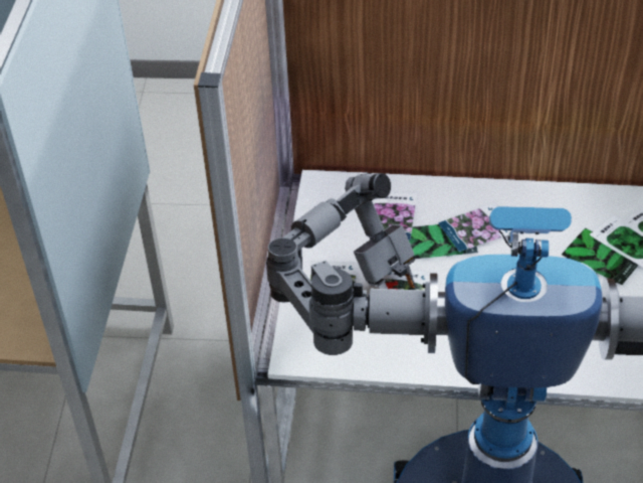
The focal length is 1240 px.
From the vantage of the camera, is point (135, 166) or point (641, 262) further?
point (135, 166)

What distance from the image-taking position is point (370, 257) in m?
2.977

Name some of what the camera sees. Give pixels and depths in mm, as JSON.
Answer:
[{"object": "pink flower seed packet", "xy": [460, 228], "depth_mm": 3213}, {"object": "green sprout seed packet", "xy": [634, 250], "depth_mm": 3146}, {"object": "green leaf seed packet", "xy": [582, 250], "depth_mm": 3157}]

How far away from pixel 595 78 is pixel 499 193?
40.9 cm

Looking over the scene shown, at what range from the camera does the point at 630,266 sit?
10.219 feet

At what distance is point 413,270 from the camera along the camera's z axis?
10.257 ft

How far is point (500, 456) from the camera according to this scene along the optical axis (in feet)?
9.247

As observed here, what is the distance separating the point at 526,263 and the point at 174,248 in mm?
2027

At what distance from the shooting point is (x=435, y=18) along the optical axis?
301.2cm

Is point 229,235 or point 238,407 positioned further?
point 238,407

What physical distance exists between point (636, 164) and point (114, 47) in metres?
1.391

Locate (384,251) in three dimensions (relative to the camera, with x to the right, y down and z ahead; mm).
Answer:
(152, 23, 2998)

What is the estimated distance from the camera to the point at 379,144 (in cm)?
332.9

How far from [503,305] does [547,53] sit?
0.868 meters

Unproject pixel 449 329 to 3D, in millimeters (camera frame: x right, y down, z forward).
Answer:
(260, 179, 2518)

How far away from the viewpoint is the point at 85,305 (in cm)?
293.1

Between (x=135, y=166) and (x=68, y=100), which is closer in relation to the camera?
(x=68, y=100)

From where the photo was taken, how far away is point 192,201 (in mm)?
4373
